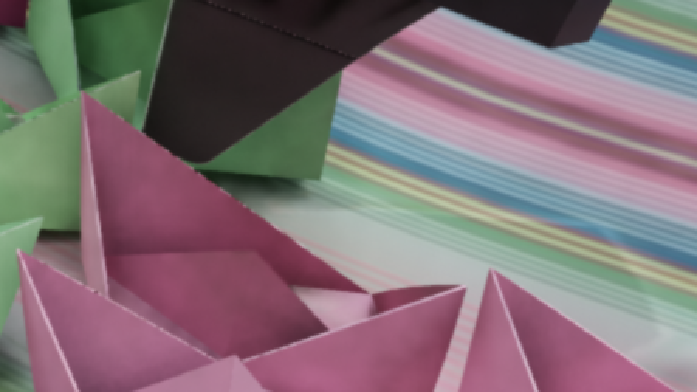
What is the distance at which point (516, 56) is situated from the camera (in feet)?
1.580

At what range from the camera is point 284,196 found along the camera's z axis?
0.437 meters

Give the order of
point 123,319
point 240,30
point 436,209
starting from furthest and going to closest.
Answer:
point 436,209 > point 240,30 > point 123,319

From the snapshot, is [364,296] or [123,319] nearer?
[123,319]

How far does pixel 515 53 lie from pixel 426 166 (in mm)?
40

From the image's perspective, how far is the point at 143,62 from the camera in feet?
1.471

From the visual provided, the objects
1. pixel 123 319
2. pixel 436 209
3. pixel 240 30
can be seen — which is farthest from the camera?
pixel 436 209

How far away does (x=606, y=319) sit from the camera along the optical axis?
15.99 inches

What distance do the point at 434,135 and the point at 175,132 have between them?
0.058 metres

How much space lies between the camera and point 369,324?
0.359 meters

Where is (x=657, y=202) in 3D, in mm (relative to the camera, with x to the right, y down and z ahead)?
(49, 1, 440)

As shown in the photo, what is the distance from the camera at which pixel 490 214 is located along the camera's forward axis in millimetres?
437

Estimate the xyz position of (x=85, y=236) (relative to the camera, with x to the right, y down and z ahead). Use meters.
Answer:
(-0.037, 0.006, 0.397)

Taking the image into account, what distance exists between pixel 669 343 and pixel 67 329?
0.305 ft

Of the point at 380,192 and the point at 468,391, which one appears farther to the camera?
the point at 380,192

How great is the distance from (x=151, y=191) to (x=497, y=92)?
0.090 m

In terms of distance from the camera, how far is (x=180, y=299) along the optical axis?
388 mm

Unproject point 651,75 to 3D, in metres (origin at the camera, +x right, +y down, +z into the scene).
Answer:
(0.052, -0.021, 0.475)

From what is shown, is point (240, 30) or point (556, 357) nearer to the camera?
point (556, 357)

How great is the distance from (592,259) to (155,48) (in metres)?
0.079

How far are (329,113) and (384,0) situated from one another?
4.3 cm

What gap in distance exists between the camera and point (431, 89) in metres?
0.473

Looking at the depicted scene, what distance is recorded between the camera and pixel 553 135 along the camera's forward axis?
18.12 inches
